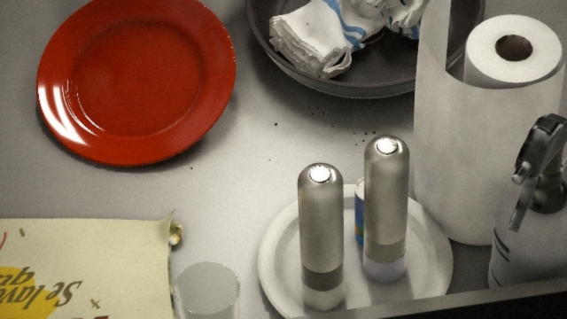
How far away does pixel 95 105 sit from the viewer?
2.21m

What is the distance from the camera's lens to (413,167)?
214.6cm

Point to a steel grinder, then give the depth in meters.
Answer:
(392, 182), 1.889 meters

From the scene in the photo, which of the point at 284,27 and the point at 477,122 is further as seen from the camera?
the point at 284,27

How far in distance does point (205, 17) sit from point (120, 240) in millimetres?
335

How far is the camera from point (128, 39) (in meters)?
2.25

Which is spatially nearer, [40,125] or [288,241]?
[288,241]

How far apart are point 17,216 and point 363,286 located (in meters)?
0.44

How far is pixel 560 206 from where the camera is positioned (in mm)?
1881

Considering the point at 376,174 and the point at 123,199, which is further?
the point at 123,199

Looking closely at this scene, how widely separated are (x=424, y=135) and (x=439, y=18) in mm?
136

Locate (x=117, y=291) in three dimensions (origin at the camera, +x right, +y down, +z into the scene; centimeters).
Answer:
(-19.6, 15.5, 203.1)

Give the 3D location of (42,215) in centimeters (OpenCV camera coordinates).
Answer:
(-29.7, 6.9, 211.6)

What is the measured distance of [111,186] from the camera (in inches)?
84.33

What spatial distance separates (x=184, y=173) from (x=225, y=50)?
0.570ft

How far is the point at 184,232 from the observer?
209.2 centimetres

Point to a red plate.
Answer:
[136, 96]

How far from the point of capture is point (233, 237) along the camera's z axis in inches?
82.09

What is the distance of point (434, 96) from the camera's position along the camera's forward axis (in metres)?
1.92
